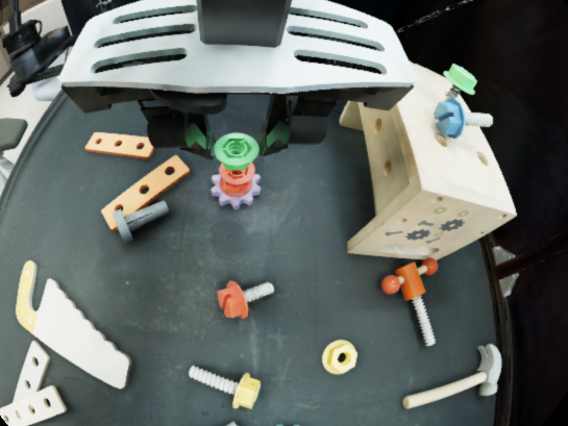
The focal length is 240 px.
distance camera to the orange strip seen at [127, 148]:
24.9 cm.
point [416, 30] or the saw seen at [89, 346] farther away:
Point [416, 30].
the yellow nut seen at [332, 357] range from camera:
18.4 cm.
